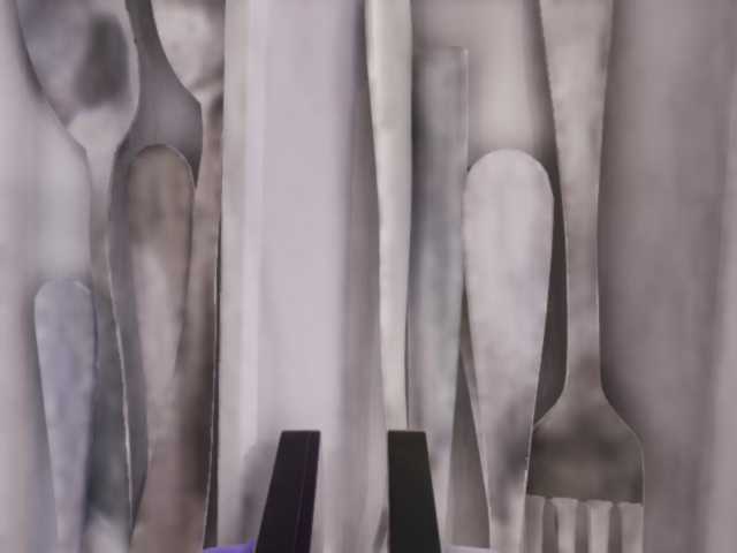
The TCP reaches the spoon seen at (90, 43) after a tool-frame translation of 2.6 in to the left, 3.1 in up and 2.6 in forward.
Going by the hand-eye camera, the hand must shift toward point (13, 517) down.
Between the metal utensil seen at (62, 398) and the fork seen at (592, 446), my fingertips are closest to the fork.
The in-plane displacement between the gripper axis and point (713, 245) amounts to 2.8 in to the right and 1.5 in up.
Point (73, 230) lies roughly 4.1 in from the fingertips.
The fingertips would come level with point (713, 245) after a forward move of 0.9 in.
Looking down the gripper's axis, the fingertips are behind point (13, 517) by 1.8 in.
